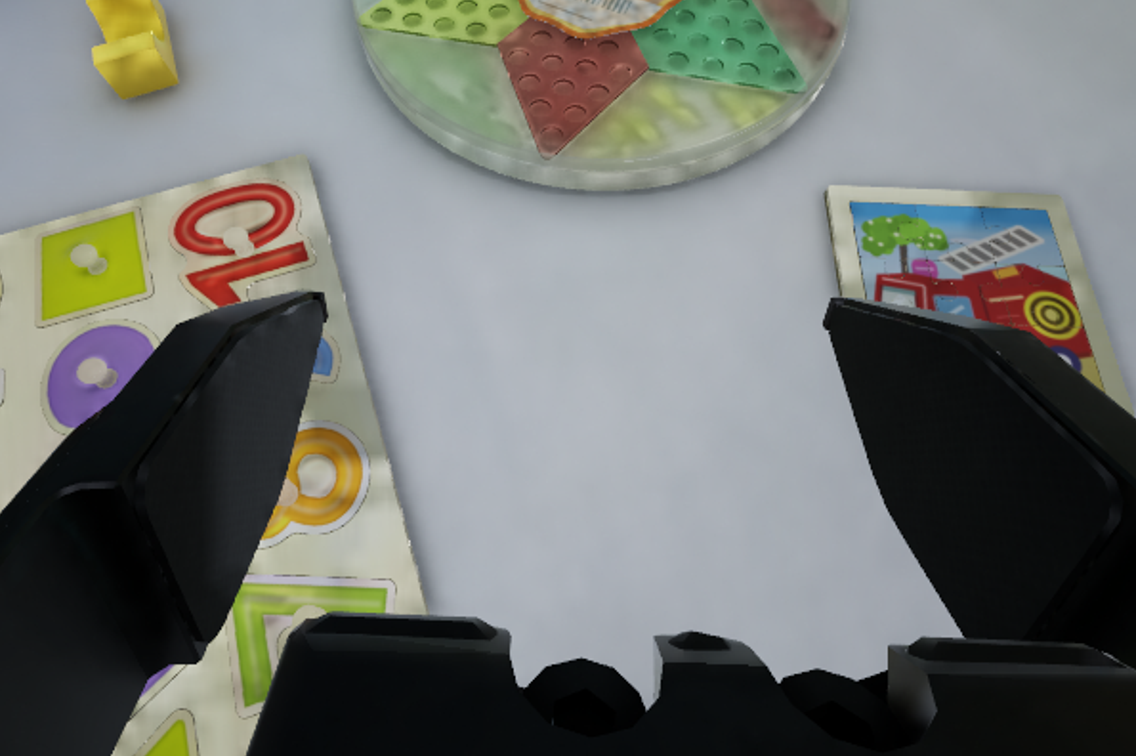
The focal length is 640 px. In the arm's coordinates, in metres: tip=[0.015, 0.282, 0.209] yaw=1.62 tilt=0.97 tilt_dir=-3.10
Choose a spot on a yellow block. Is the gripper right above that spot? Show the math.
Yellow block: at (130, 67)
Where the gripper would land: (546, 475)
Error right in the picture ≈ -0.220 m
Error up in the picture ≈ 0.199 m
Picture right, in the arm's axes = (cos(yaw), sin(yaw)) = (cos(1.62), sin(1.62)) = (-0.049, 0.999)
Picture up, in the arm's axes = (-sin(yaw), cos(yaw)) = (-0.999, -0.049)
Move = error right · picture right + error up · picture up = -0.220 · (-0.049, 0.999) + 0.199 · (-0.999, -0.049) = (-0.188, -0.230) m
Target = tip + move = (0.015, 0.282) + (-0.188, -0.230) = (-0.173, 0.052) m
Length of the move = √((-0.188)² + (-0.230)²) = 0.297 m
Lined up (within 0.02 m)? 0.297 ≥ 0.02, so no
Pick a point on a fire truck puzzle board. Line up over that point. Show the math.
Fire truck puzzle board: at (1073, 268)
Where the gripper would land: (546, 475)
Error right in the picture ≈ 0.235 m
Error up in the picture ≈ 0.098 m
Picture right, in the arm's axes = (cos(yaw), sin(yaw)) = (cos(1.62), sin(1.62)) = (-0.049, 0.999)
Picture up, in the arm's axes = (-sin(yaw), cos(yaw)) = (-0.999, -0.049)
Move = error right · picture right + error up · picture up = 0.235 · (-0.049, 0.999) + 0.098 · (-0.999, -0.049) = (-0.109, 0.230) m
Target = tip + move = (0.015, 0.282) + (-0.109, 0.230) = (-0.094, 0.512) m
Length of the move = √((-0.109)² + 0.230²) = 0.255 m
Lined up before moving (within 0.02 m)? 0.255 ≥ 0.02, so no
